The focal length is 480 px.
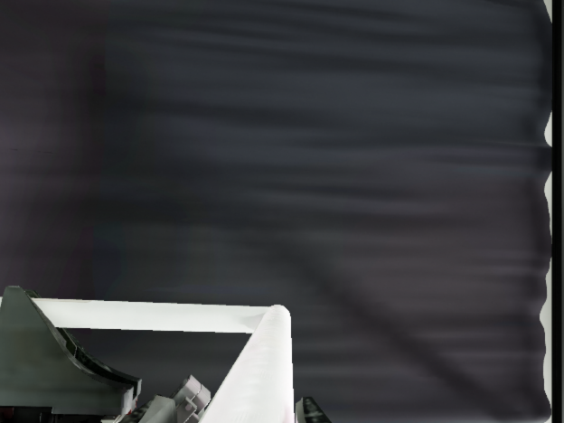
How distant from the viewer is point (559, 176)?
1.39m

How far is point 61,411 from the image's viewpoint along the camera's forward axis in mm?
324

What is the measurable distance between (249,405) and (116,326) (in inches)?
11.52

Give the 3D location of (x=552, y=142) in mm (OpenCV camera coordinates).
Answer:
(785, -200, 1429)

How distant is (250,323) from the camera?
1.251ft

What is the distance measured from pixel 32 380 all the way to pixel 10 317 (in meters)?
0.05

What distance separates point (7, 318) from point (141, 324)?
9.5 centimetres

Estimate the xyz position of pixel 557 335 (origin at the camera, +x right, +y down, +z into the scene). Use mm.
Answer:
(769, 349, 1364)

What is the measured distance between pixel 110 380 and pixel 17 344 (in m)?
0.07

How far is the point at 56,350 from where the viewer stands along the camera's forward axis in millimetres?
340

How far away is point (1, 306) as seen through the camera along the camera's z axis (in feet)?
1.14

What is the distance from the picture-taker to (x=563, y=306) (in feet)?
4.42

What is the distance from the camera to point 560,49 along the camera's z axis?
1.43 meters

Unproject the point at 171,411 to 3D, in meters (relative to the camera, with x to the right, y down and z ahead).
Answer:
(-0.029, 0.052, 0.124)

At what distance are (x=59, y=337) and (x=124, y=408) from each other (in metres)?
0.07

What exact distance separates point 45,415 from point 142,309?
0.10 m

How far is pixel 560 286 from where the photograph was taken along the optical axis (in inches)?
53.25

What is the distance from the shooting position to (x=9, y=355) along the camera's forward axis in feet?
1.09
